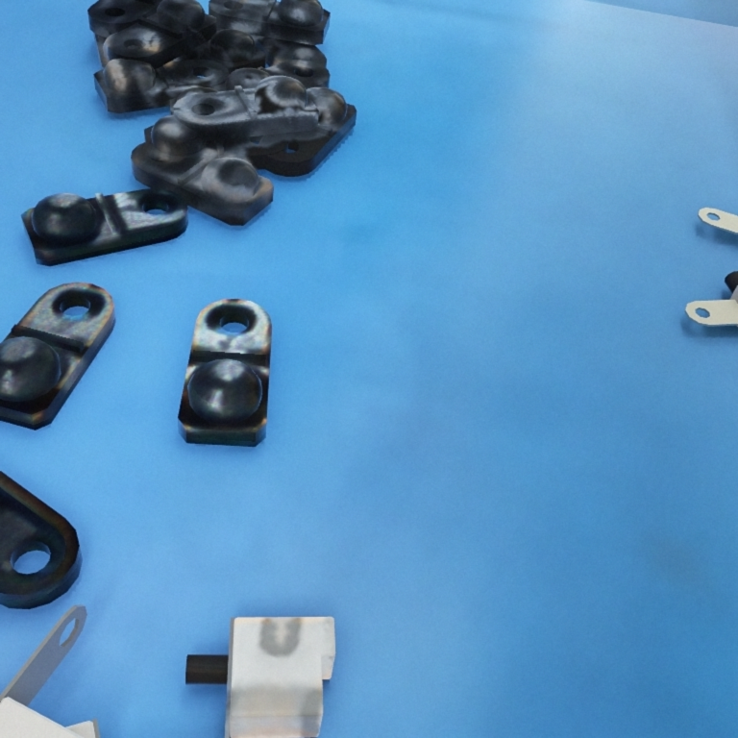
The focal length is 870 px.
Query: Where along the depth axis is the spot at pixel (95, 323), counting from the camera? Answer in meters. Leave out the unit.
Result: 0.210
Query: Depth-wise, which is further back, the black bracket at pixel (78, 232) or the white blocky component at pixel (287, 693)?
Result: black bracket
Query: Tell me the distance between the spot at pixel (7, 600) and the white blocky component at pixel (287, 693). Answer in meters. Leave out the unit.
Result: 0.055
Query: Give me the direct distance from the spot at pixel (251, 403) to the black bracket at pixel (78, 232). Answer in meters. Leave out the unit.
Result: 0.075
Query: Which is the more faraway one, the spot at pixel (258, 411) or the spot at pixel (7, 600)?
Result: spot at pixel (258, 411)
Query: Depth estimate for the spot at pixel (210, 341), please. Answer in meters. Leave out the unit.
Result: 0.210
Query: Estimate how far the spot at pixel (210, 341) lies from the spot at pixel (158, 52) in the physical scene. Answer in meters. Leave out the unit.
Result: 0.128
Query: What's the depth to the spot at pixel (68, 299)? Answer in meters. Leave out the unit.
Result: 0.215
